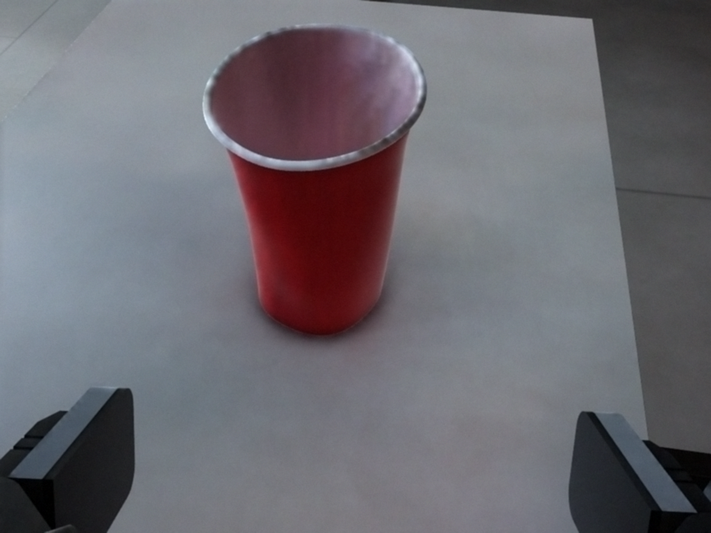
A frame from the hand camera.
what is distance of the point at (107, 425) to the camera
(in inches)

About 5.1 inches.

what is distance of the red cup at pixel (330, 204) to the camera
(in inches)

About 11.9 inches.

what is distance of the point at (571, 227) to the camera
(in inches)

About 16.9 inches.

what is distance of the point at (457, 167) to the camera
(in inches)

About 18.5 inches.

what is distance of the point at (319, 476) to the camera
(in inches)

About 12.4 inches.

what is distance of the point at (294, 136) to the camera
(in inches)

About 14.6 inches.

